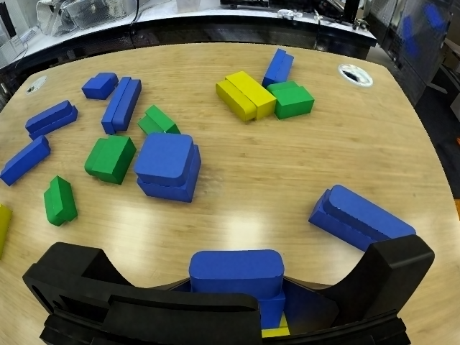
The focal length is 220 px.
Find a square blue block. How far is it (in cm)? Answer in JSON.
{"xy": [170, 164], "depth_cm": 23.2}
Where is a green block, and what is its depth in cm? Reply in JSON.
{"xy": [108, 151], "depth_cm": 27.9}
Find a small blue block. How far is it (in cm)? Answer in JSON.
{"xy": [97, 87], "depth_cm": 36.6}
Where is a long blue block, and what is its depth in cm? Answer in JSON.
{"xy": [21, 160], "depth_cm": 28.0}
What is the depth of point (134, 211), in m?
0.266
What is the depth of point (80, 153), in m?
0.319
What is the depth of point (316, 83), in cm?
40.4
